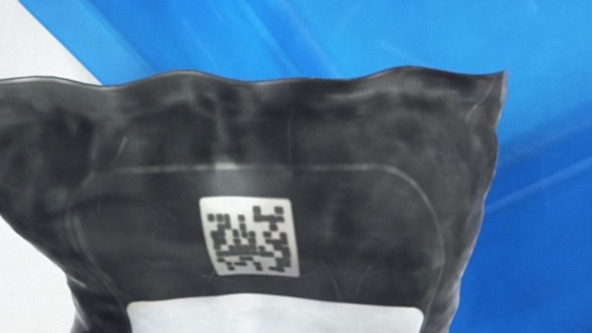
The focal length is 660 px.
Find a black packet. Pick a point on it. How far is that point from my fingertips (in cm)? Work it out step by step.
Where the fingertips would meet: pixel (259, 325), depth ~ 13.7 cm
Black packet: pixel (338, 229), depth ~ 9.3 cm
Forward = object depth - fingertip depth = 9.3 - 13.7 = -4.4 cm
Right of the fingertips ~ 1.1 cm
Down from the fingertips ~ -2.3 cm
Total distance = sqrt(forward**2 + right**2 + down**2) = sqrt((-4.4)**2 + 1.1**2 + (-2.3)**2) = 5.1 cm
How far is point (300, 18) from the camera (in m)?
0.203
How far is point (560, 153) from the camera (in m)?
0.229
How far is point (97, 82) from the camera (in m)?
0.219
